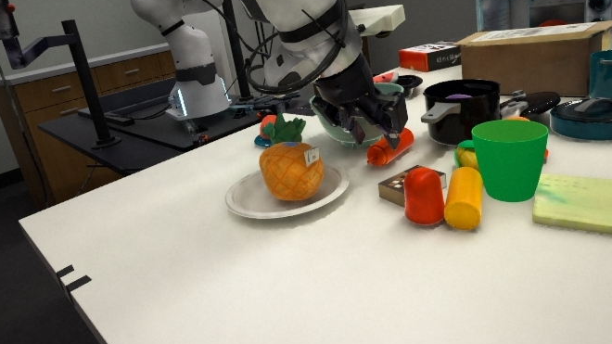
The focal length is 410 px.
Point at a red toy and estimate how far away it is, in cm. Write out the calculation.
Position in the image: (427, 184)
Edges: (423, 167), (425, 225)
Apparent span = √((425 - 423)² + (225 - 167)²) = 58 px
Real span ≈ 6.3 cm
Depth = focal length × real span / apparent span = 410 × 6.3 / 58 = 44.5 cm
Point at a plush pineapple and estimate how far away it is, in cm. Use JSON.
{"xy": [288, 168], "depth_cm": 52.1}
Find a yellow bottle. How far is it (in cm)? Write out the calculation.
Position in the image: (469, 216)
Edges: (447, 197), (482, 199)
Apparent span = √((482 - 447)² + (199 - 197)²) = 35 px
Real span ≈ 3.7 cm
Depth = focal length × real span / apparent span = 410 × 3.7 / 35 = 43.3 cm
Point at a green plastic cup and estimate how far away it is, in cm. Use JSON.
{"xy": [517, 163], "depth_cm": 44.1}
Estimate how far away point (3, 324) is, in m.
1.67
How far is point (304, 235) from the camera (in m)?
0.48
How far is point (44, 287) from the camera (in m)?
1.88
